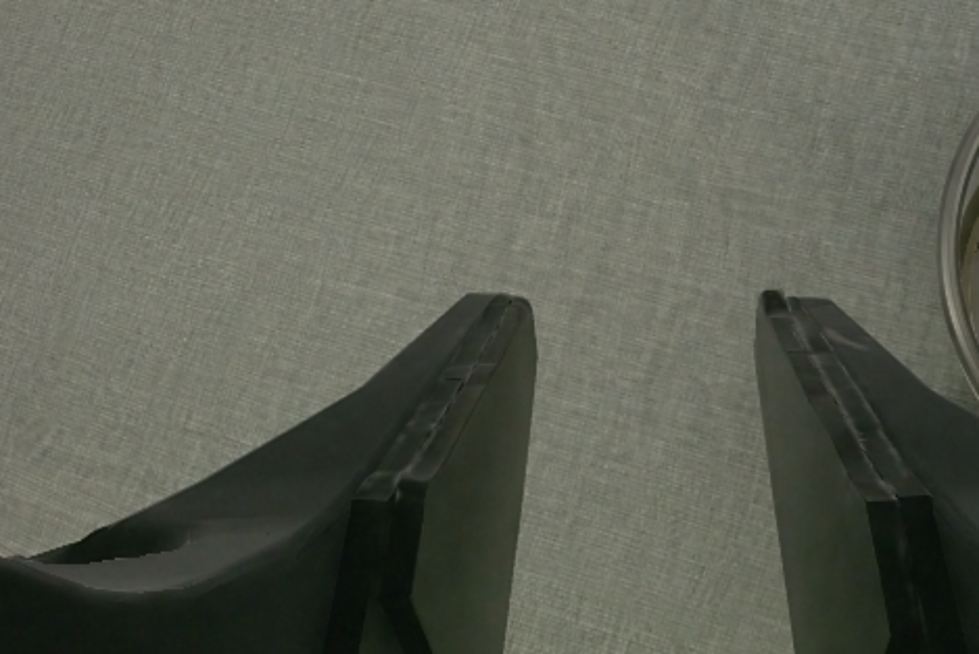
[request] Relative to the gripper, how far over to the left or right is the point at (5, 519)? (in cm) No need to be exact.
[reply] 15 centimeters to the left.
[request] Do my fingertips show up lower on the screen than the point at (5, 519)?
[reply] No.
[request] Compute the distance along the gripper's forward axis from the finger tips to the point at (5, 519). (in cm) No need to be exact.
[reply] Around 4 centimeters.
